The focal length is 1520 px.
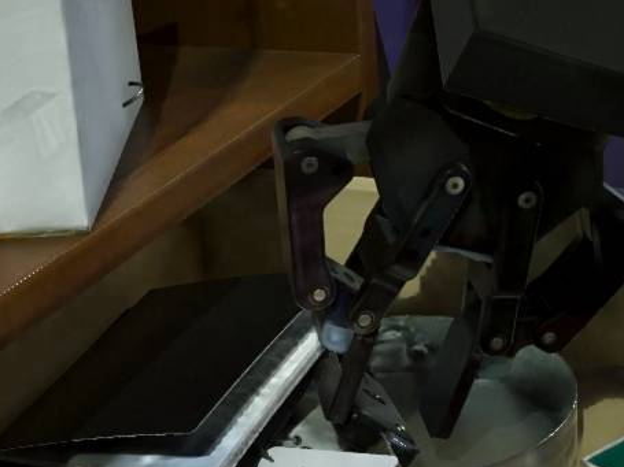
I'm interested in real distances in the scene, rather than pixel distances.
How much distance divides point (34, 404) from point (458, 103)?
19.9cm

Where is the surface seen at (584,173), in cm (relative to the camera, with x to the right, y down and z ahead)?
(9.0, -2.0, 50.2)

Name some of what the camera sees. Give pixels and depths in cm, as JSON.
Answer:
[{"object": "booklet", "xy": [242, 334], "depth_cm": 55.0}]

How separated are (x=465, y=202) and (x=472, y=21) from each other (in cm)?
13.0

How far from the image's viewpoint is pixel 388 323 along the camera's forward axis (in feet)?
2.062

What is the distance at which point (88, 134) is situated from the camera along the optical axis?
0.482m

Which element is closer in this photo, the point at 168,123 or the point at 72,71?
the point at 72,71

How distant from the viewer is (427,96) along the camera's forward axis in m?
0.473

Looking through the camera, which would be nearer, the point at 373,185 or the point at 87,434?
the point at 87,434

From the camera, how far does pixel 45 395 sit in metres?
0.559

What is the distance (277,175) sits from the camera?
0.501 metres

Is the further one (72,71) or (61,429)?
(61,429)

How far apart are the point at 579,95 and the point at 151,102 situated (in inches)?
10.01

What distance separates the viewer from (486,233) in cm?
50.6

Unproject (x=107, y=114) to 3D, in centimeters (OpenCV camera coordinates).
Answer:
(-7.0, -4.1, 52.2)

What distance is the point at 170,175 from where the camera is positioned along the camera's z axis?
1.711 ft

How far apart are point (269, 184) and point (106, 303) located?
91mm

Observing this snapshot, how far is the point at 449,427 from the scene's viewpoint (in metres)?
0.541
